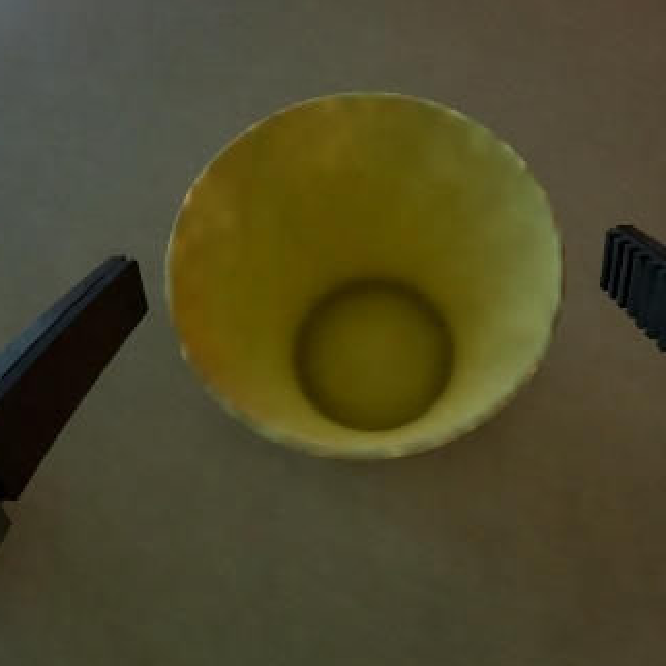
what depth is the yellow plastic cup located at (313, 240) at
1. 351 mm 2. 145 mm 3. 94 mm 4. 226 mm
2
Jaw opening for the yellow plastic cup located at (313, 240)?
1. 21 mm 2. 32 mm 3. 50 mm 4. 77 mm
4
